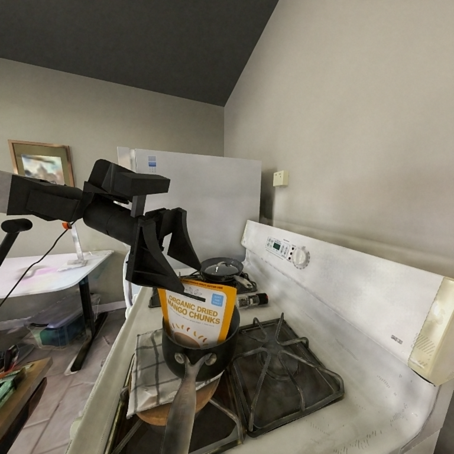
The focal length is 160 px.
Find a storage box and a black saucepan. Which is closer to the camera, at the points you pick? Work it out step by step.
Storage box: pixel (55, 326), depth ≈ 127.8 cm
Black saucepan: pixel (195, 358), depth ≈ 27.2 cm
Compare the depths: 27.2 < 127.8
Closer: black saucepan
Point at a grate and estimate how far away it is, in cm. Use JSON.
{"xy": [301, 412], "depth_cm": 29.0}
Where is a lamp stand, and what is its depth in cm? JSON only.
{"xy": [81, 259], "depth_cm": 134.9}
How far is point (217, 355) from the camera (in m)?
0.283
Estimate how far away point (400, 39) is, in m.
0.435
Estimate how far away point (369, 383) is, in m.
0.332
